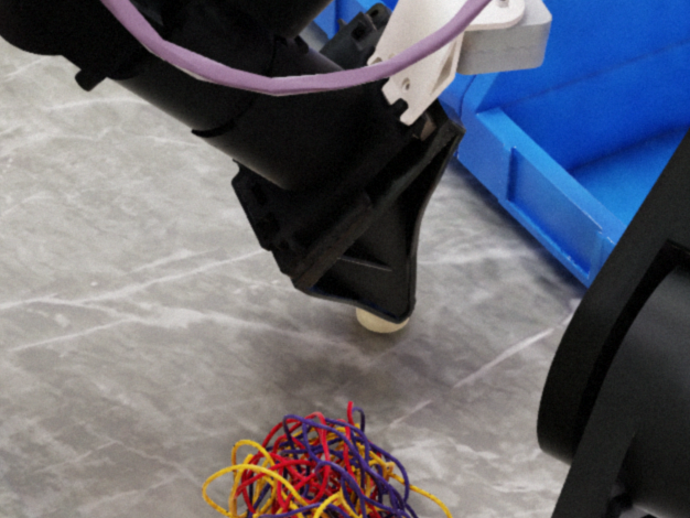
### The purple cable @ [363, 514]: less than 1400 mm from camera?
Yes

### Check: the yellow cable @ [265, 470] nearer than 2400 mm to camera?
Yes

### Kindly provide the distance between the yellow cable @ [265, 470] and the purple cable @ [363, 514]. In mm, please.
That's roughly 45 mm.

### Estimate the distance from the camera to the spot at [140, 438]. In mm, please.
1123 mm.

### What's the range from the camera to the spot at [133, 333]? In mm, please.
1174 mm.

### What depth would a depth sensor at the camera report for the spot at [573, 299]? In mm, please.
Looks like 1209 mm.

